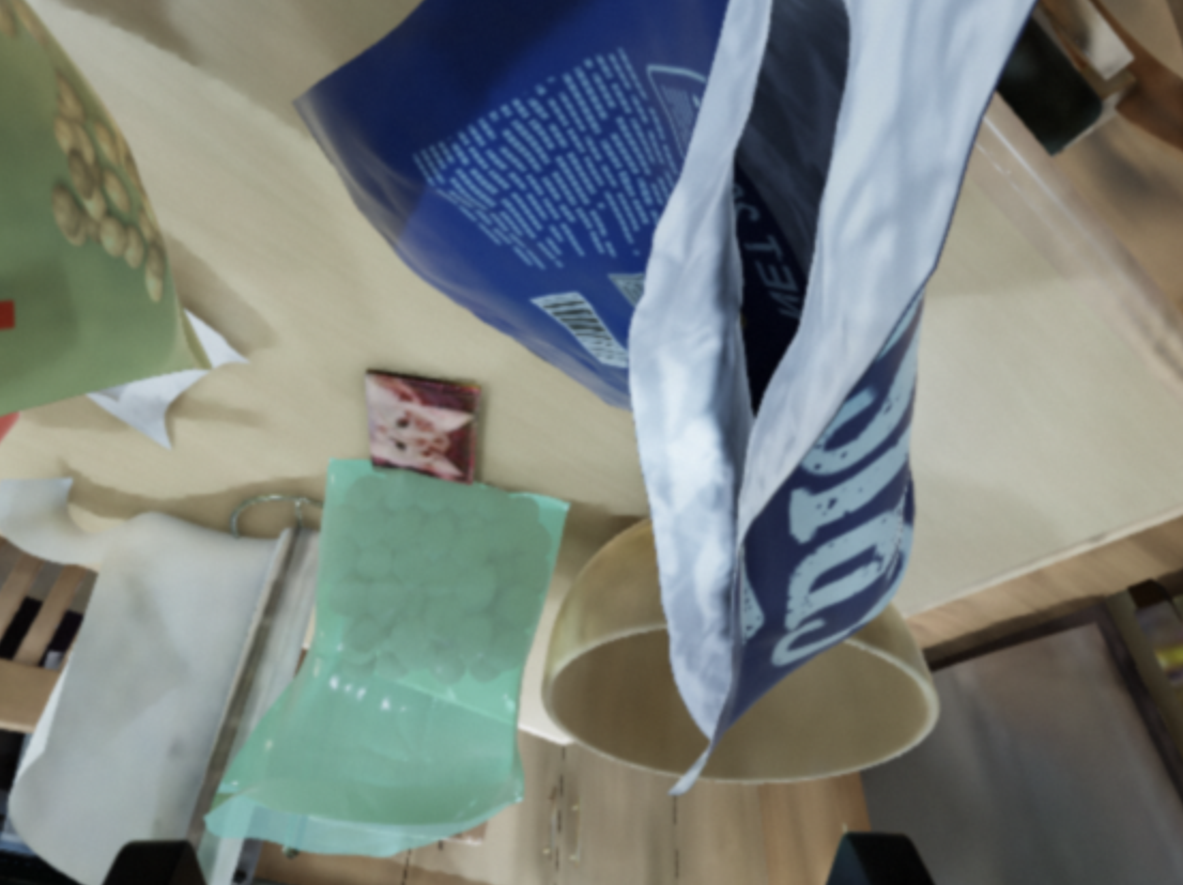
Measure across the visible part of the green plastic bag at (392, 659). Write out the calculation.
Actual size ≈ 25.0 cm
Endpoints: (354, 854), (429, 476)
Size in the image = √((429 - 354)² + (854 - 476)²) = 385 px
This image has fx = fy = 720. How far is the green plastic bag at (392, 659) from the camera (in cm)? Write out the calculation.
Distance from the camera = focal length · actual size / size in the image = 720 · 25.0 / 385 = 46.8 cm
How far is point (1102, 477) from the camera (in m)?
0.475
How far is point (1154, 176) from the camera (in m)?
1.068
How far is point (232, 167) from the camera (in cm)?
36.7
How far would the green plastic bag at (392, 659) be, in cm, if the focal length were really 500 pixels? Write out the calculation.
Distance from the camera = focal length · actual size / size in the image = 500 · 25.0 / 385 = 32.5 cm
